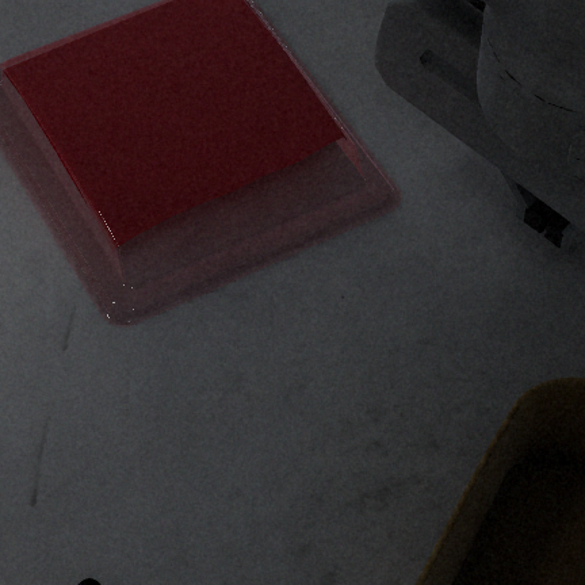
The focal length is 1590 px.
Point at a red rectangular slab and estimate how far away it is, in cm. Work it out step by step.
Pixel: (159, 152)
Opposite edges: (35, 208), (318, 82)
Span in pixels = sqrt((318 - 35)^2 + (208 - 82)^2) = 310 px
Physical span ≈ 15.1 cm
Distance = focal length * physical span / span in pixels = 1590 * 15.1 / 310 = 77.4 cm
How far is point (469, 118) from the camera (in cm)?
69.8
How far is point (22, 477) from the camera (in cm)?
68.4
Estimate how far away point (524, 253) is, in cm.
75.6
